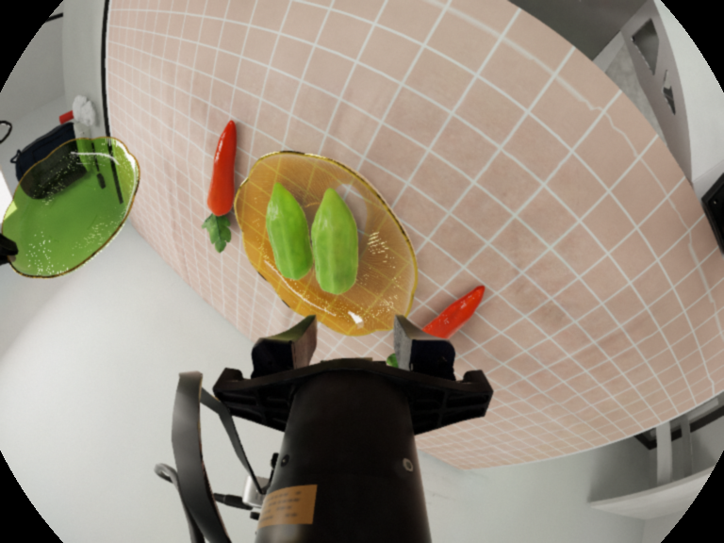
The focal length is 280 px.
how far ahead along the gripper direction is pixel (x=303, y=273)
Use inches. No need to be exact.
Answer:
about 6 in
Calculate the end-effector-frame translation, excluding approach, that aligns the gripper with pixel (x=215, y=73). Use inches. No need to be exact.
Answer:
left 7 in; up 10 in
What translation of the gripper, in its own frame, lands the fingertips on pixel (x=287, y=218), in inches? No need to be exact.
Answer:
left 3 in; up 3 in; forward 4 in
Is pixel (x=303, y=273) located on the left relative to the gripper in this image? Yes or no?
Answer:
yes
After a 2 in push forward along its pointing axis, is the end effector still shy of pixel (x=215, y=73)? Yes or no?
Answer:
yes
